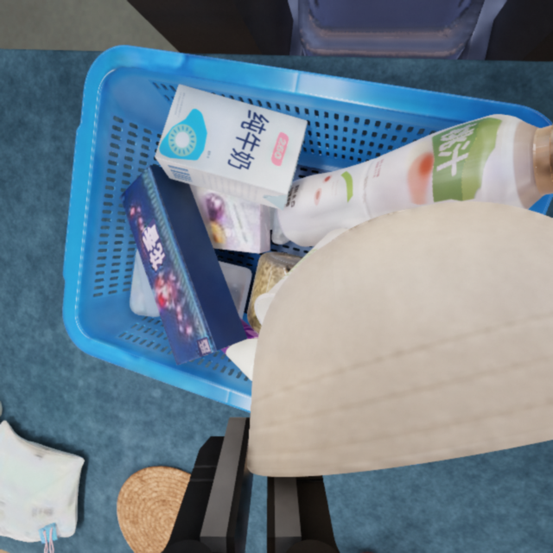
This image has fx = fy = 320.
Give the depth of the milk carton @ [238, 150] relative to the camera. A rough figure will do. Spell it out.
ten inches
What is the direct line distance between pixel [340, 47] and pixel [60, 425]? A rough figure will do. Spell it out.
twenty-eight inches
How far does the milk carton @ [238, 150] sit from the dark blue box @ [157, 232]? A rough figure will do. Spell it out.
four inches
Looking at this photo, what's the depth of the beige bowl @ [455, 305]? A rough figure will do. Spell it out.
two inches
How far does pixel [524, 224] lie from the point of view of this shot? A rough figure will do. Spell it out.
three inches
